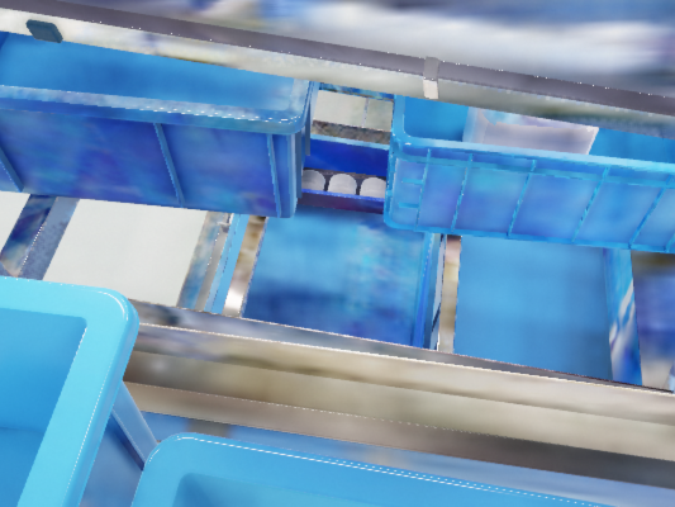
For my depth test, please say which of the spot at pixel <565, 222> and the spot at pixel <165, 86> is the farther object.
=> The spot at pixel <165, 86>, I'd say.
Along the viewing direction, how far away is the spot at pixel <104, 75>?
=> It's about 93.6 centimeters away.
When you look at this photo, can you tell me which of the two, the spot at pixel <166, 114> or the spot at pixel <337, 493>, is positioned farther away from the camera that took it?
=> The spot at pixel <166, 114> lies farther out.
Can you see whether the spot at pixel <223, 481> or the spot at pixel <90, 90> is farther from the camera?
=> The spot at pixel <90, 90> is the farther one.
What's the distance between the spot at pixel <90, 90> and the spot at pixel <337, 493>?
=> 77.5 centimeters or so.
How far is the spot at pixel <565, 222> to the spot at pixel <223, 481>?
=> Best guess: 56.3 centimeters.
